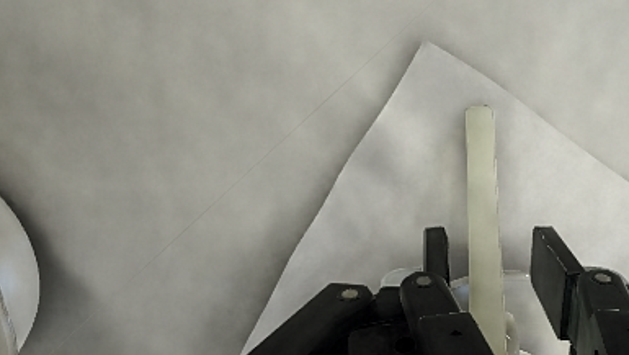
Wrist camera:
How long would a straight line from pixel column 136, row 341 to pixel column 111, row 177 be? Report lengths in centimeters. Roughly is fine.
8
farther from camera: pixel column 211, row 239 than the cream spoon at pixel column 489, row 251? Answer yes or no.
yes
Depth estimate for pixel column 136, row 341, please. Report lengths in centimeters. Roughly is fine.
24
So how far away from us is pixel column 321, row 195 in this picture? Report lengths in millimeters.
207
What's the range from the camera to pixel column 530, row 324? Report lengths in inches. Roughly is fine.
8
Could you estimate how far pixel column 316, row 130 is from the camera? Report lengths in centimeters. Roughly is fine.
20
